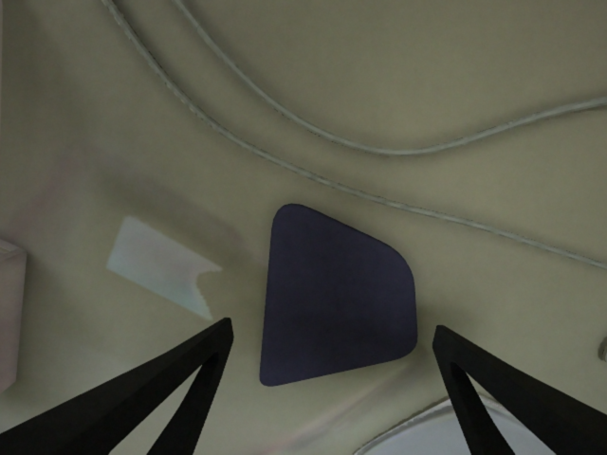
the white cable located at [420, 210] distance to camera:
9.9 centimetres
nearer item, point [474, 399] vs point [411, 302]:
point [474, 399]
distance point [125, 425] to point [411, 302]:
12.7 centimetres
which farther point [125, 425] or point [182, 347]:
point [182, 347]
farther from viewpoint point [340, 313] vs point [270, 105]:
point [340, 313]
